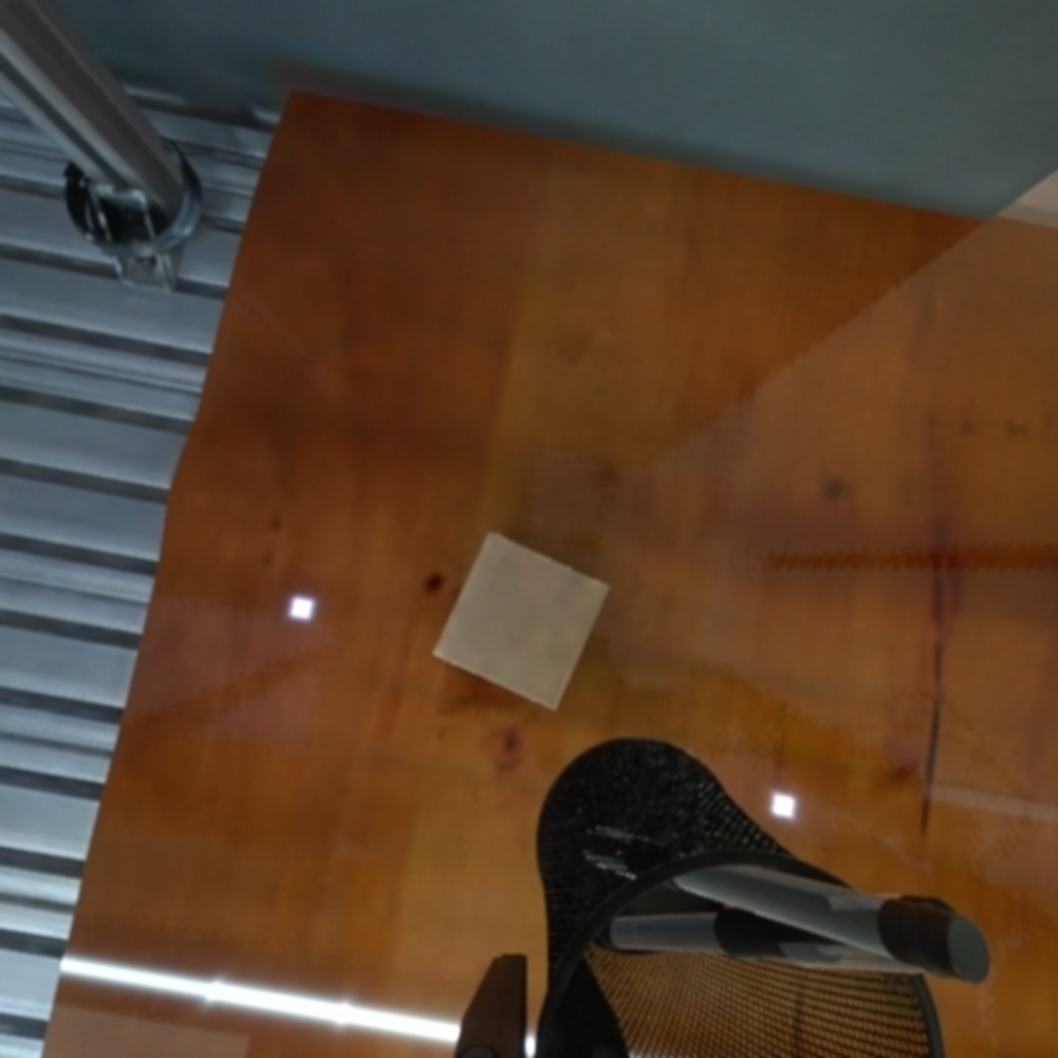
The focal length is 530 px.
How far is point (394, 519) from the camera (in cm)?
29.6
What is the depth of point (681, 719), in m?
0.293
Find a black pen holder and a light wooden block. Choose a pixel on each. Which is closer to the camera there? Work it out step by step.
Black pen holder: pixel (574, 908), depth: about 13.7 cm
Light wooden block: pixel (516, 647), depth: about 23.0 cm
Depths: 13.7 < 23.0
Closer to the camera: black pen holder
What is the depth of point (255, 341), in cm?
30.1
